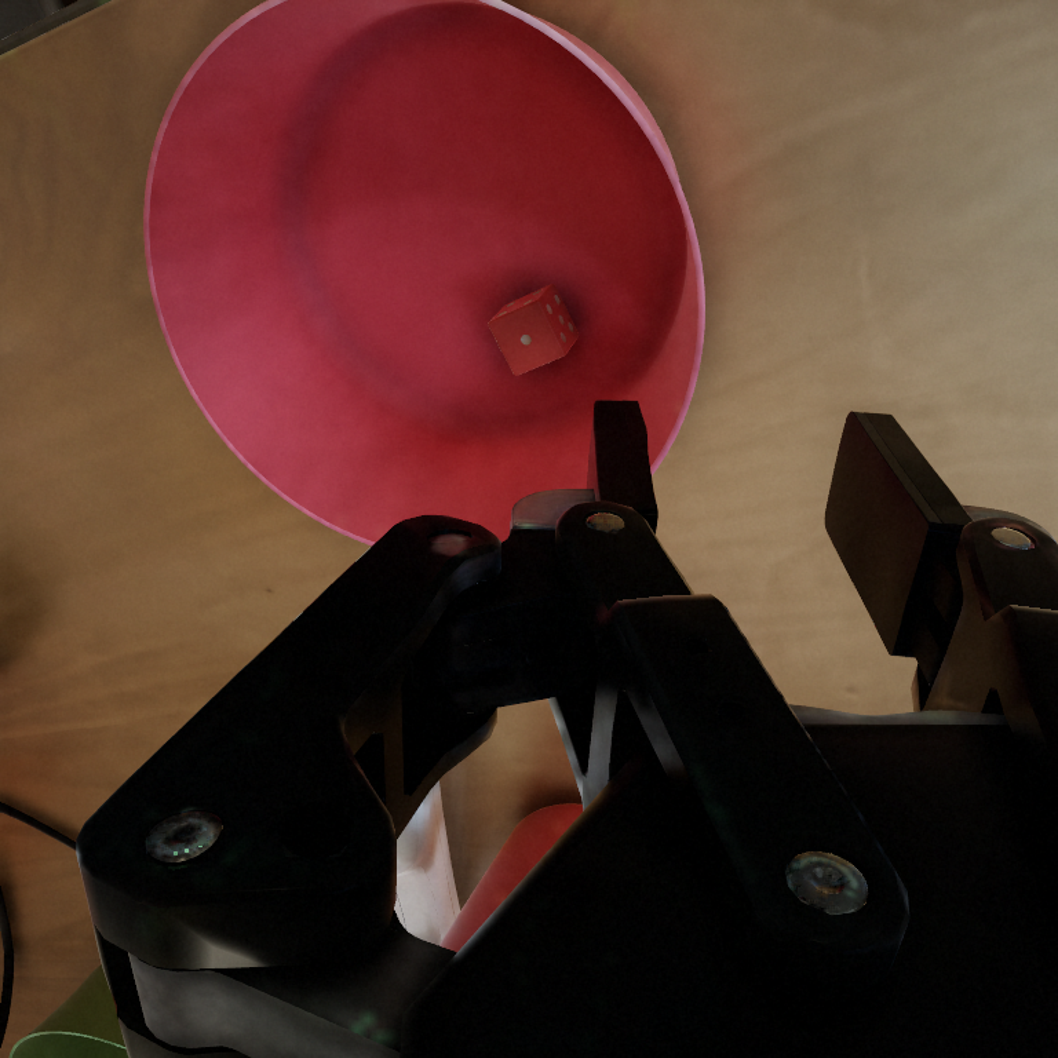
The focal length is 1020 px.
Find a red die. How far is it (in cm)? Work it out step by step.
Position in the image: (524, 329)
Edges: (500, 348), (568, 313)
Span in the image = sqrt((568 - 500)^2 + (348 - 313)^2) = 76 px
Actual span ≈ 1.9 cm
Distance = focal length * actual span / span in the image = 1020 * 1.9 / 76 = 25.5 cm
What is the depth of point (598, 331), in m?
0.244
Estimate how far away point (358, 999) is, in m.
0.076
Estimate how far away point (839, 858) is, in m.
0.073
